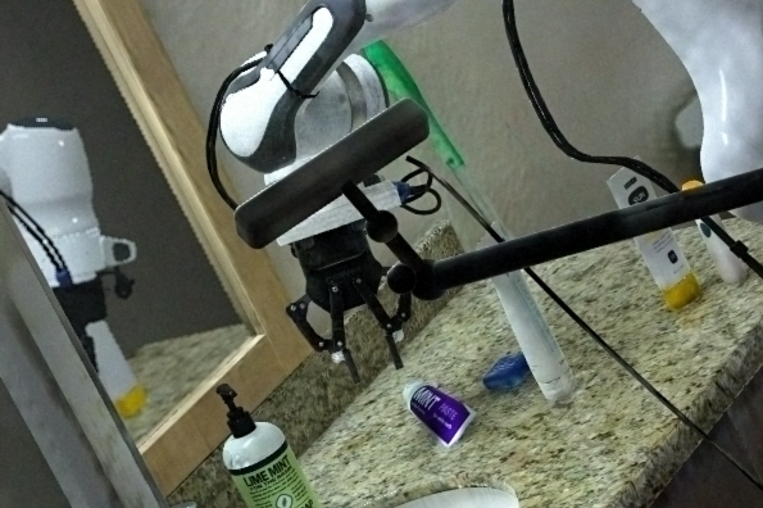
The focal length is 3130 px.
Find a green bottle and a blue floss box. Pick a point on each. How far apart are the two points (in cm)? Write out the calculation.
Green bottle: pixel (271, 485), depth ≈ 319.1 cm
Blue floss box: pixel (502, 377), depth ≈ 336.5 cm
Gap in the image plane ≈ 25.8 cm
Depth gap = 336.5 - 319.1 = 17.4 cm
Total distance = sqrt(gap in the image plane^2 + depth gap^2) = sqrt(25.8^2 + 17.4^2) = 31.1 cm
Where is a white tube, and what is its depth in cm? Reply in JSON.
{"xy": [662, 244], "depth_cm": 334.5}
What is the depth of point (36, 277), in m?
2.358
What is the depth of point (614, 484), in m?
3.007
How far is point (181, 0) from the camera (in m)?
3.460
